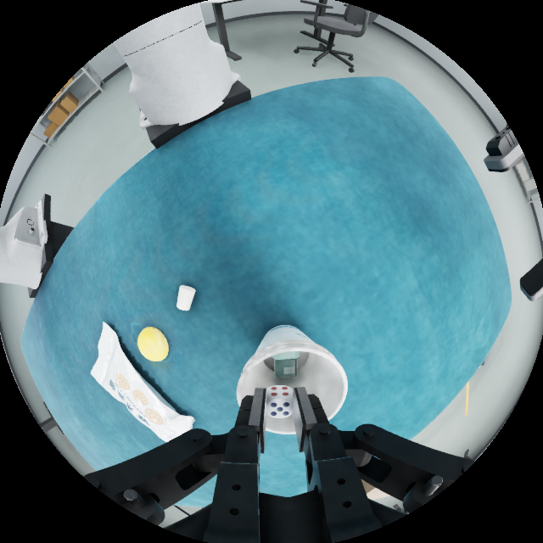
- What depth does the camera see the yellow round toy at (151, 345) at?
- ~0.188 metres
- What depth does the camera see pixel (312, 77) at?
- ~0.988 metres
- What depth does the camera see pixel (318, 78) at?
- ~0.988 metres
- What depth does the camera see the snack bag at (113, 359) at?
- ~0.192 metres
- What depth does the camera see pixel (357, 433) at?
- ~0.053 metres
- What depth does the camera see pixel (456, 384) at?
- ~0.201 metres
